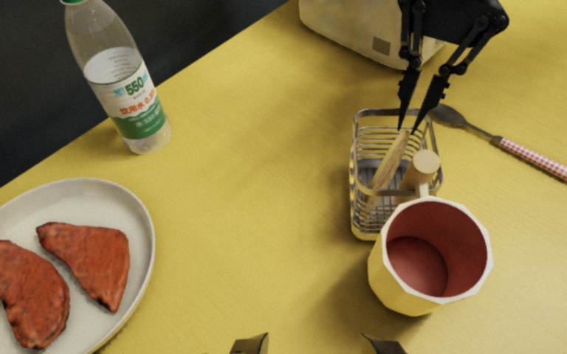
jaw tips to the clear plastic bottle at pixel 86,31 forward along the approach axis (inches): 5.7
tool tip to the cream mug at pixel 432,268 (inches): 8.3
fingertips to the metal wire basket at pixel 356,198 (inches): 7.2
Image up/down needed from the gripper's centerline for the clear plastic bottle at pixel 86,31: up
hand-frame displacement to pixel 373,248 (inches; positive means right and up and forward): 2.2, 1.4, 5.2
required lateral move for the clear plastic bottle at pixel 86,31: left
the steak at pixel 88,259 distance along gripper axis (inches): 7.9
